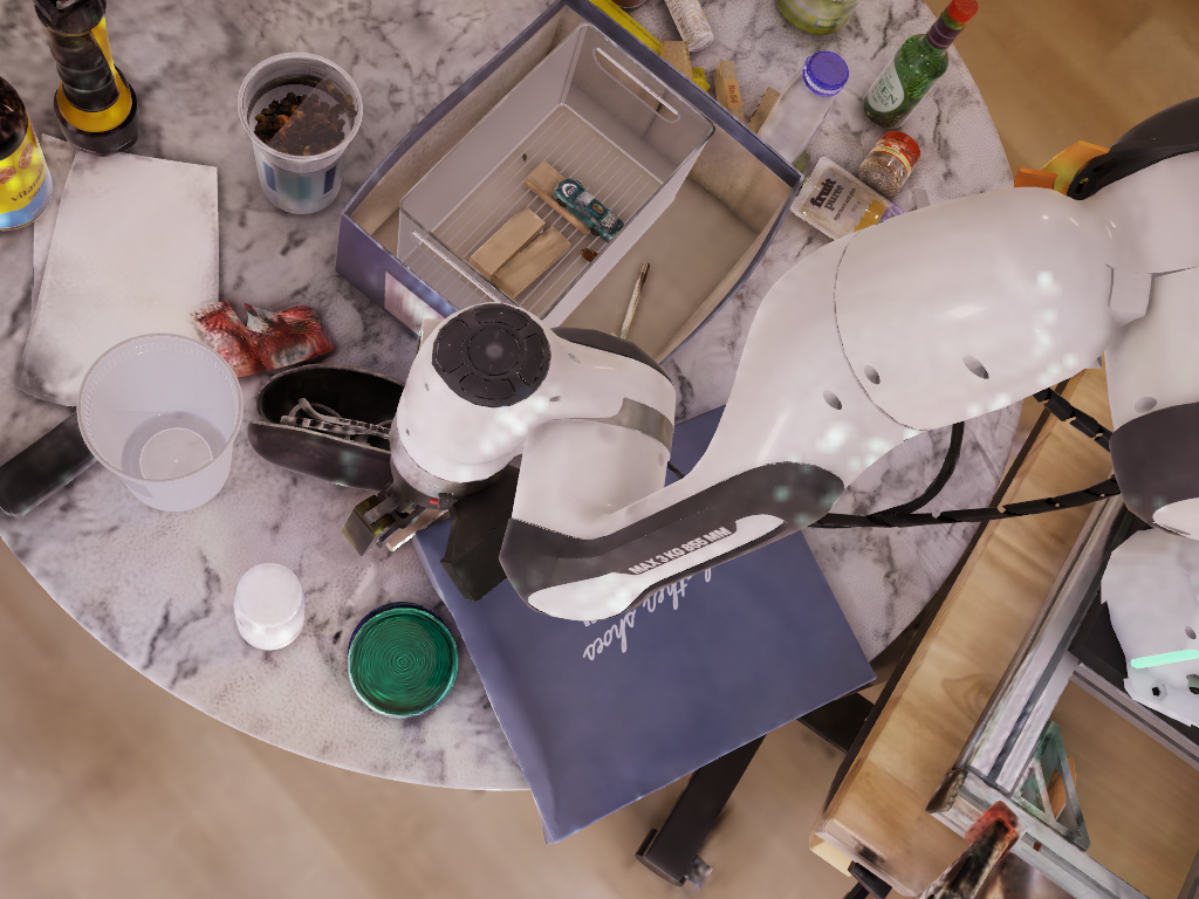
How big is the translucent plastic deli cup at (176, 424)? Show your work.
Actual size ≈ 13.7 cm
Endpoints: (103, 353), (228, 474)
Apparent size = sqrt((228 - 103)^2 + (474 - 353)^2) = 174 px
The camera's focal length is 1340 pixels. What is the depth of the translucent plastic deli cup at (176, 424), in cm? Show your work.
Distance from the camera = focal length * actual size / apparent size = 1340 * 13.7 / 174 = 105.5 cm
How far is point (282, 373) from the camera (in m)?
1.09
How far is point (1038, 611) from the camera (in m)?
1.17
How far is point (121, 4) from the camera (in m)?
1.22
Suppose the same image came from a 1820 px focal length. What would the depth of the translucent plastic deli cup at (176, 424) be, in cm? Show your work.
Distance from the camera = focal length * actual size / apparent size = 1820 * 13.7 / 174 = 143.3 cm
